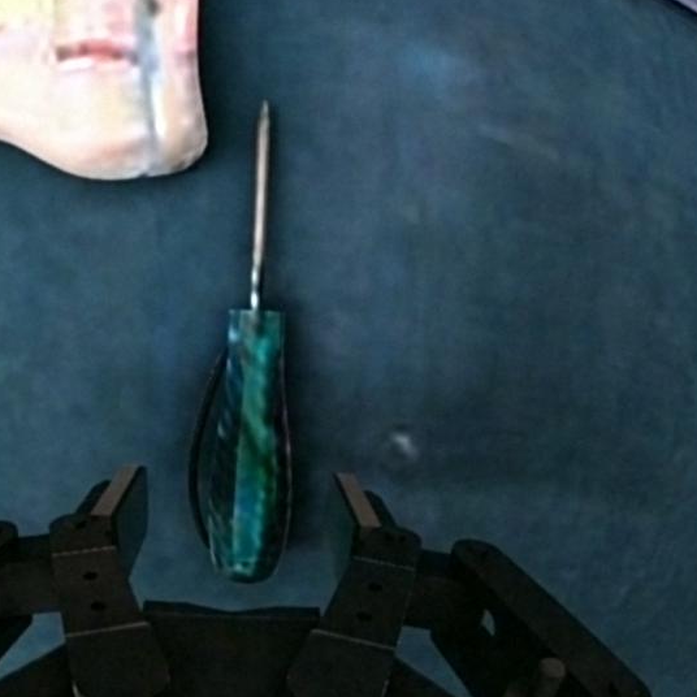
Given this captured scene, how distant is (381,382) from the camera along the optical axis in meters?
0.180

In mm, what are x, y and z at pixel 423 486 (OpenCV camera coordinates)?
(28, 50, 188)

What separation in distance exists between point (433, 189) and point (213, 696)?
163 millimetres

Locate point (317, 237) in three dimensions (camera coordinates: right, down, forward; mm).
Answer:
(-9, -37, 171)

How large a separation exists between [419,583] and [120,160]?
0.441 feet

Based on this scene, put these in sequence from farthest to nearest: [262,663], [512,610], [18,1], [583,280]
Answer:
[583,280], [18,1], [512,610], [262,663]

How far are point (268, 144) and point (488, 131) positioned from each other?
0.078 m

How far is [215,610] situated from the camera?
0.255ft

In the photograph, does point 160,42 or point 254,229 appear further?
point 254,229

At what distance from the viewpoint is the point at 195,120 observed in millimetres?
135

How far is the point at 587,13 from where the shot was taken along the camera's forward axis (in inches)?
7.07

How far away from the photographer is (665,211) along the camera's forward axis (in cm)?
19.4

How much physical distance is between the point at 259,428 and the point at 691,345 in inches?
7.51

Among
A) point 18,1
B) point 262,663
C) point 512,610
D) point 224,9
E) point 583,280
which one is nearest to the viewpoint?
point 262,663

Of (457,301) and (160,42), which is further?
(457,301)

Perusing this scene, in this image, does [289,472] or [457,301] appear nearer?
[289,472]

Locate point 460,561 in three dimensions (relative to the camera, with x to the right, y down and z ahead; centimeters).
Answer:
(2.5, 4.3, 10.3)

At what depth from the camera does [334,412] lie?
178 mm

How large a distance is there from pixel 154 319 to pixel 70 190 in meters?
0.054

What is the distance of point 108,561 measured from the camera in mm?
76

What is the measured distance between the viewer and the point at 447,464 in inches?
7.42

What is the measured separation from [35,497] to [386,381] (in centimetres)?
13.5

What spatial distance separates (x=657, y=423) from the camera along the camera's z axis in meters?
0.205
